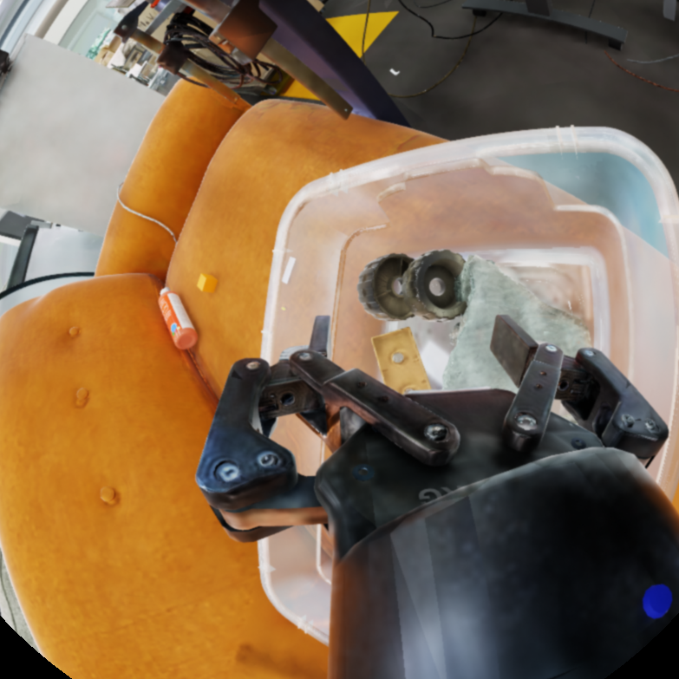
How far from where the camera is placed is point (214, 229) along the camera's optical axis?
55.7cm

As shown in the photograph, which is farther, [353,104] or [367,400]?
[353,104]

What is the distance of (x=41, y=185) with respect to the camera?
50.8cm

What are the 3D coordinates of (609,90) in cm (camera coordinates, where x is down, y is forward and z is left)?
(-64.8, 43.9, -75.5)

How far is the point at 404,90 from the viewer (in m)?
0.818

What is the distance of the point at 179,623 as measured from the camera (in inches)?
9.07

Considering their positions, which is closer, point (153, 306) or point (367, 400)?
point (367, 400)

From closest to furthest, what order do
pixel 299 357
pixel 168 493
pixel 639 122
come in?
pixel 299 357, pixel 168 493, pixel 639 122

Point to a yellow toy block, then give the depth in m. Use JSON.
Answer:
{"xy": [408, 371], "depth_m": 0.289}

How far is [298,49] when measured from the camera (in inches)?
11.98

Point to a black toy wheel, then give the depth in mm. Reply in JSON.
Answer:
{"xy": [447, 303], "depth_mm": 262}

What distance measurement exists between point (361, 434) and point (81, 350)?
59.7 centimetres

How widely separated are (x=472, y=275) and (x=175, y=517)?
41.8cm

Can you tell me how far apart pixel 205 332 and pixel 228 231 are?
0.634 ft

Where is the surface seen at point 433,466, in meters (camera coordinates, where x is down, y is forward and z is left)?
(0.031, 0.071, -0.022)

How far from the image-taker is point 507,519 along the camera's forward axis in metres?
0.033

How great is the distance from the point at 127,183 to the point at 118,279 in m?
0.263

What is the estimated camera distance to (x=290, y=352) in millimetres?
126

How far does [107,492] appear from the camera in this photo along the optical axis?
0.307m

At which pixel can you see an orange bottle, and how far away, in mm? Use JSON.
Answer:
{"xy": [178, 332], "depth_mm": 544}
